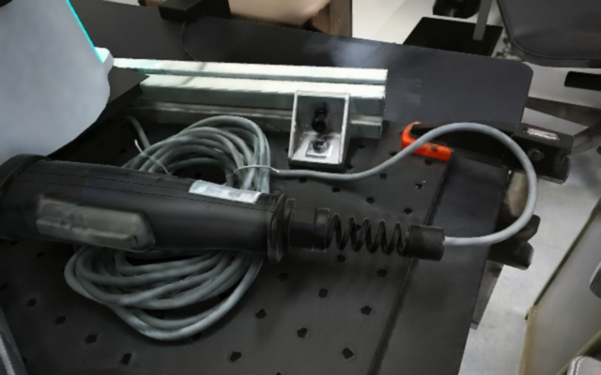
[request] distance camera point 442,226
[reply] around 26.6 cm
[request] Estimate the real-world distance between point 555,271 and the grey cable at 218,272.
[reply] around 80.6 cm
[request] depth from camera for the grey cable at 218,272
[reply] around 21.9 cm
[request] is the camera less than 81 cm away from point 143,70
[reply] yes
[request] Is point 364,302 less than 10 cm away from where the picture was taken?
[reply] no
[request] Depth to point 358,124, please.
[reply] around 30.5 cm
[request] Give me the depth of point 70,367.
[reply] around 20.6 cm
